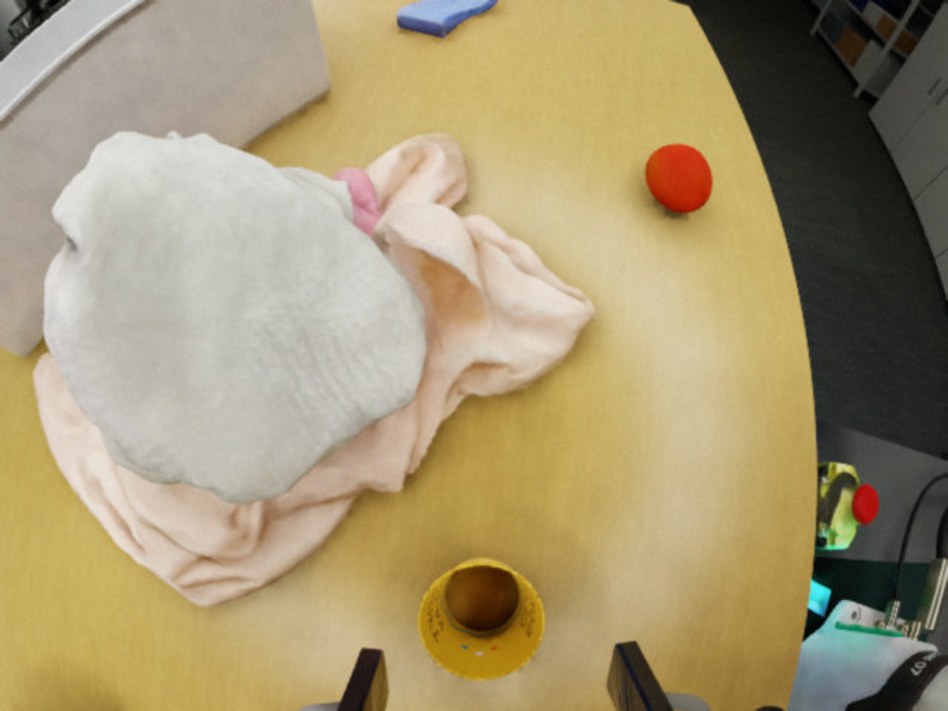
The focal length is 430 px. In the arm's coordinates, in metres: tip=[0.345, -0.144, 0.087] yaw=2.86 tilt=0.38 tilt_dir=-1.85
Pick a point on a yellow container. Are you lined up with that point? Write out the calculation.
Yellow container: at (492, 631)
Spot straight below the gripper: (490, 614)
Error right in the picture ~ 0.001 m
Error up in the picture ~ -0.008 m
Picture right, in the arm's axes = (cos(yaw), sin(yaw)) = (cos(2.86), sin(2.86)) = (-0.961, 0.278)
Picture up, in the arm's axes = (-sin(yaw), cos(yaw)) = (-0.278, -0.961)
Move = error right * picture right + error up * picture up = 0.001 * (-0.961, 0.278) + (-0.008) * (-0.278, -0.961) = (0.001, 0.008) m
Target = tip + move = (0.345, -0.144) + (0.001, 0.008) = (0.346, -0.136) m
Length of the move = sqrt(0.001**2 + 0.008**2) = 0.008 m
Lined up (within 0.02 m)? 0.008 < 0.02, so yes
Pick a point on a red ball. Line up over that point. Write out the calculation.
Red ball: at (686, 169)
Spot straight below the gripper: (490, 614)
Error right in the picture ~ 0.120 m
Error up in the picture ~ 0.236 m
Picture right, in the arm's axes = (cos(yaw), sin(yaw)) = (cos(2.86), sin(2.86)) = (-0.961, 0.278)
Picture up, in the arm's axes = (-sin(yaw), cos(yaw)) = (-0.278, -0.961)
Move = error right * picture right + error up * picture up = 0.120 * (-0.961, 0.278) + 0.236 * (-0.278, -0.961) = (-0.181, -0.193) m
Target = tip + move = (0.345, -0.144) + (-0.181, -0.193) = (0.164, -0.337) m
Length of the move = sqrt((-0.181)**2 + (-0.193)**2) = 0.265 m
Lined up before moving (within 0.02 m)? 0.265 >= 0.02, so no
